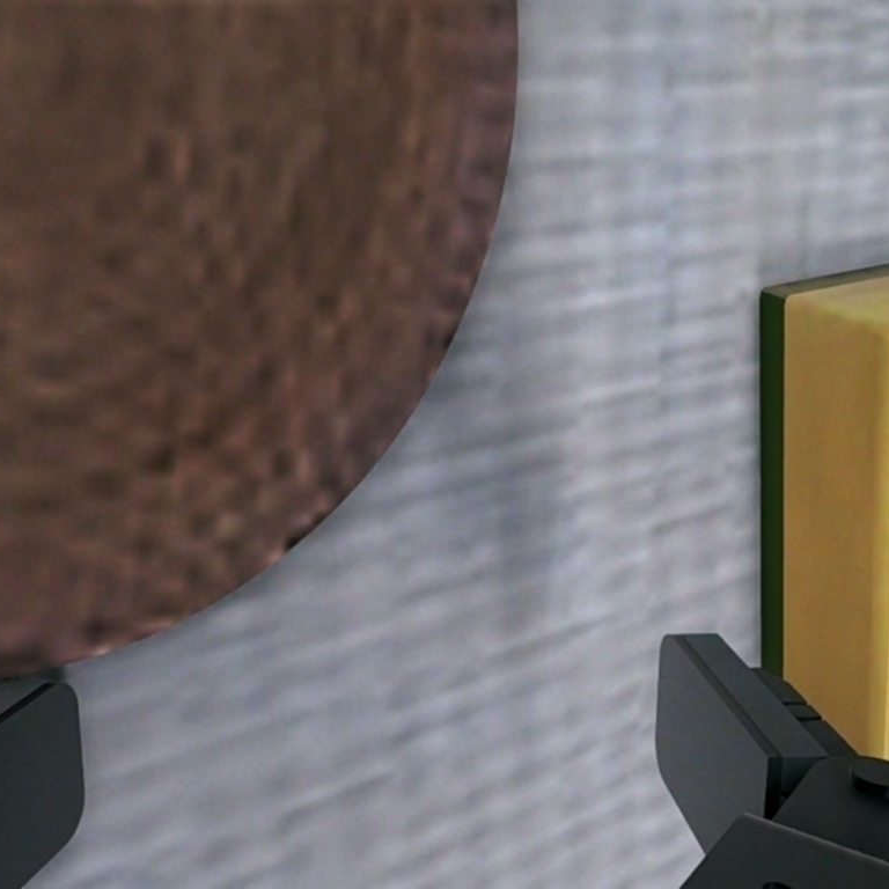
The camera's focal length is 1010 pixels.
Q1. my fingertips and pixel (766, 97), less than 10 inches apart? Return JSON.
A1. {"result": true}

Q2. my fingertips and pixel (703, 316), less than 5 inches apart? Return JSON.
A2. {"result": true}

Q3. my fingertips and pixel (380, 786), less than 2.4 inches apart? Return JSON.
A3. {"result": true}

